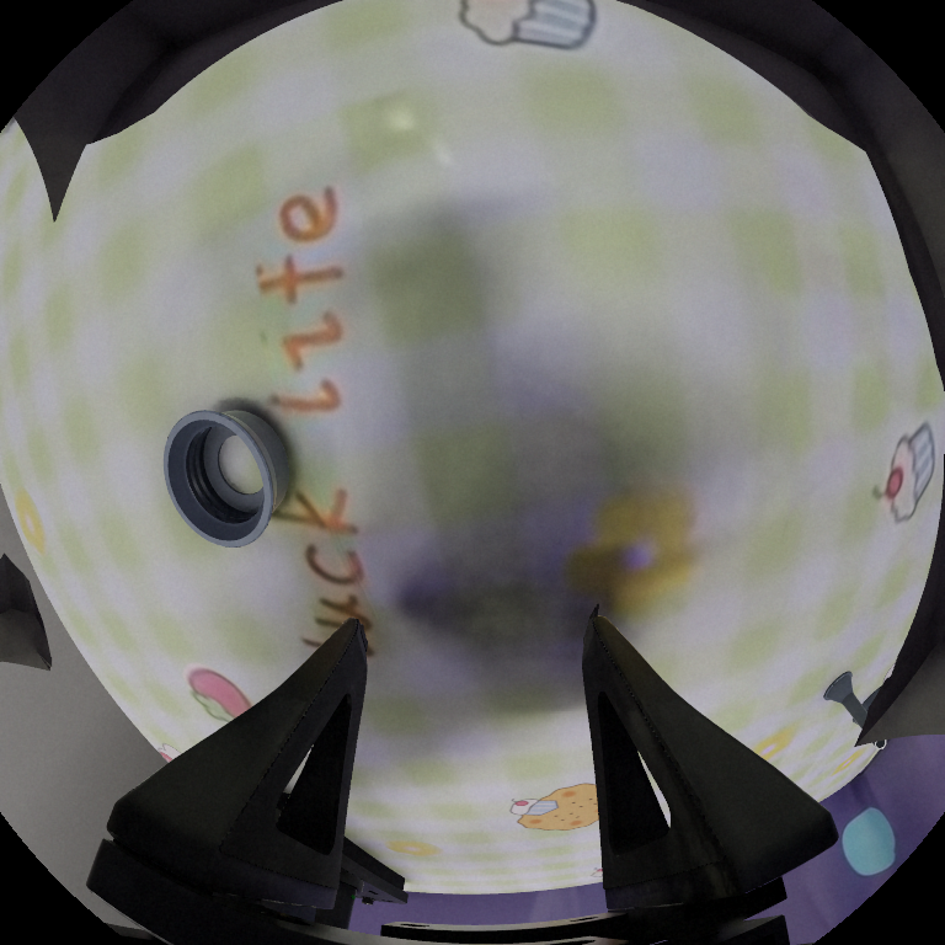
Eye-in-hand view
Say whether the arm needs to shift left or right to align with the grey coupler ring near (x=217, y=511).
Left

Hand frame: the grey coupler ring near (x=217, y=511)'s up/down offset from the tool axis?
2.9 cm up

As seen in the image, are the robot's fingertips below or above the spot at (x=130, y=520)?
Below

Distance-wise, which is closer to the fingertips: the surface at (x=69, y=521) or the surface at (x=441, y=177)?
The surface at (x=441, y=177)

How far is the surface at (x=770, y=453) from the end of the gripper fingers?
~9.7 cm

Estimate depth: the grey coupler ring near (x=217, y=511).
~9.5 cm

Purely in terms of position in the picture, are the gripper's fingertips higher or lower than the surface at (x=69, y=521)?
Lower

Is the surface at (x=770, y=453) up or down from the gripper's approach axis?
Up

